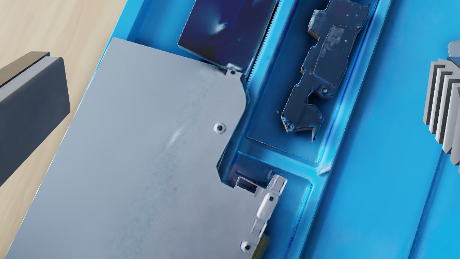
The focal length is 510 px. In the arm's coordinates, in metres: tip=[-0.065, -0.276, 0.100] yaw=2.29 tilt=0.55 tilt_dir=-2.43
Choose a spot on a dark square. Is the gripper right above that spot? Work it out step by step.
Dark square: at (223, 19)
Going straight down, the gripper lands at: (255, 138)
Error right in the picture ~ -0.012 m
Error up in the picture ~ 0.042 m
Picture right, in the arm's axes = (cos(yaw), sin(yaw)) = (cos(2.29), sin(2.29)) = (-0.659, 0.752)
Picture up, in the arm's axes = (-sin(yaw), cos(yaw)) = (-0.752, -0.659)
Move = error right * picture right + error up * picture up = -0.012 * (-0.659, 0.752) + 0.042 * (-0.752, -0.659) = (-0.024, -0.037) m
Target = tip + move = (-0.065, -0.276) + (-0.024, -0.037) = (-0.089, -0.313) m
Length of the move = sqrt((-0.024)**2 + (-0.037)**2) = 0.044 m
Lined up (within 0.02 m)? 0.044 >= 0.02, so no
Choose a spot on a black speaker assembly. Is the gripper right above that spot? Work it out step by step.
Black speaker assembly: at (328, 52)
Going straight down, the gripper lands at: (255, 138)
Error right in the picture ~ 0.026 m
Error up in the picture ~ 0.032 m
Picture right, in the arm's axes = (cos(yaw), sin(yaw)) = (cos(2.29), sin(2.29)) = (-0.659, 0.752)
Picture up, in the arm's axes = (-sin(yaw), cos(yaw)) = (-0.752, -0.659)
Move = error right * picture right + error up * picture up = 0.026 * (-0.659, 0.752) + 0.032 * (-0.752, -0.659) = (-0.041, -0.002) m
Target = tip + move = (-0.065, -0.276) + (-0.041, -0.002) = (-0.106, -0.278) m
Length of the move = sqrt((-0.041)**2 + (-0.002)**2) = 0.041 m
Lined up (within 0.02 m)? 0.041 >= 0.02, so no
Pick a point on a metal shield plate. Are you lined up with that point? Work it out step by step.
Metal shield plate: at (101, 245)
Going straight down, the gripper lands at: (255, 138)
Error right in the picture ~ -0.051 m
Error up in the picture ~ -0.038 m
Picture right, in the arm's axes = (cos(yaw), sin(yaw)) = (cos(2.29), sin(2.29)) = (-0.659, 0.752)
Picture up, in the arm's axes = (-sin(yaw), cos(yaw)) = (-0.752, -0.659)
Move = error right * picture right + error up * picture up = -0.051 * (-0.659, 0.752) + (-0.038) * (-0.752, -0.659) = (0.062, -0.013) m
Target = tip + move = (-0.065, -0.276) + (0.062, -0.013) = (-0.003, -0.289) m
Length of the move = sqrt(0.062**2 + (-0.013)**2) = 0.063 m
Lined up (within 0.02 m)? 0.063 >= 0.02, so no
